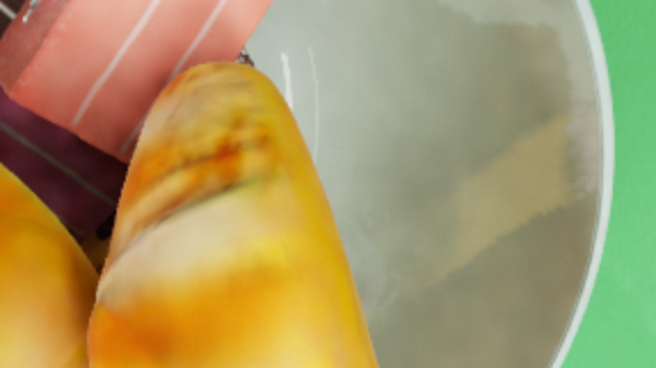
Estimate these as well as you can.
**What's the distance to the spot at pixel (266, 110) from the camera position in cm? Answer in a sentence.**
In camera coordinates, the spot at pixel (266, 110) has a depth of 18.3 cm.

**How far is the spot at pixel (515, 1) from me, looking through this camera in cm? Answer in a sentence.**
The camera is separated from the spot at pixel (515, 1) by 20.9 cm.

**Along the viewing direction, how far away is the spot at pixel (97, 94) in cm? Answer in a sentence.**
Judging by eye, the spot at pixel (97, 94) is 20.9 cm from the camera.

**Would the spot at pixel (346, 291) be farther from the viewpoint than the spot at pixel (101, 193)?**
No.

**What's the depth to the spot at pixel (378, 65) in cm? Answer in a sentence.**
The spot at pixel (378, 65) appears at a camera distance of 26.1 cm.

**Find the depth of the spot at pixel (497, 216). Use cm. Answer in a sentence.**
The estimated depth of the spot at pixel (497, 216) from the camera is 24.2 cm.

